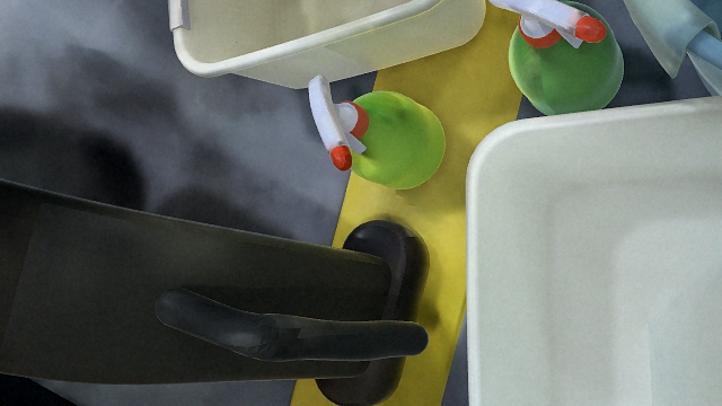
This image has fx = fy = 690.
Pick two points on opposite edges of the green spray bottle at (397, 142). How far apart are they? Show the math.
Actual span ~ 9.2 cm
Endpoints: (394, 189), (401, 93)
Span in pixels = sqrt((401 - 394)**2 + (189 - 93)**2) = 96 px
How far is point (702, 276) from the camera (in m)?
0.537
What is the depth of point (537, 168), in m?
0.532
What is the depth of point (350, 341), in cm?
46.4
